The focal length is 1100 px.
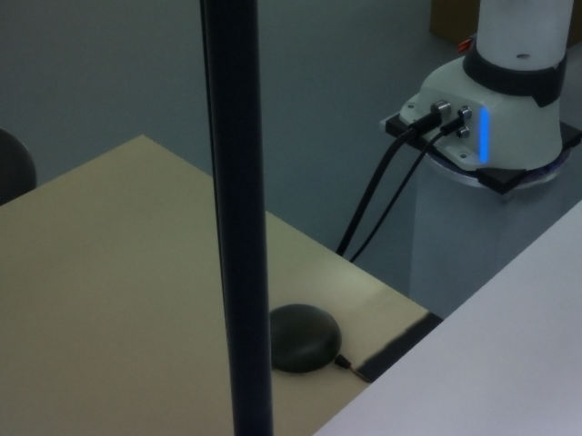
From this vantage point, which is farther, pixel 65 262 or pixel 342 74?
pixel 342 74

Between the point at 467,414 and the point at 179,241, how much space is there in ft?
1.375

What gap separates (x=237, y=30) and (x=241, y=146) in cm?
7.3

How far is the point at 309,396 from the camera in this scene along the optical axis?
1.033 m

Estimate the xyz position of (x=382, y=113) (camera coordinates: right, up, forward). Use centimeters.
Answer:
(22.5, 25.7, 271.0)

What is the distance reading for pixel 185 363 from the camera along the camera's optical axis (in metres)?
1.069

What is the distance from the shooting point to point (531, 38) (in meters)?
1.312

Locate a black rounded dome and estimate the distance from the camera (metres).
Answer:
[317, 332], 1.061 metres

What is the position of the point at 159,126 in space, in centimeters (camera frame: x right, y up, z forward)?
(-32.0, 22.3, 267.7)

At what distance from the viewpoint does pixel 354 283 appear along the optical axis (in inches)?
45.61

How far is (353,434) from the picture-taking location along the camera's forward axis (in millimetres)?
918

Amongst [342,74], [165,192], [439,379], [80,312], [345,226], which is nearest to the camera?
[439,379]

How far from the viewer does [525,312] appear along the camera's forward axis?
40.69 inches

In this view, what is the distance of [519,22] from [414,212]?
111.9cm

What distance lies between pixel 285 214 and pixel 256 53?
1.806 m

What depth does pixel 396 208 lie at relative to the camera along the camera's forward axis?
7.900 ft

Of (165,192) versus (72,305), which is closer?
(72,305)

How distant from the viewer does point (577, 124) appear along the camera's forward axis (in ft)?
8.728
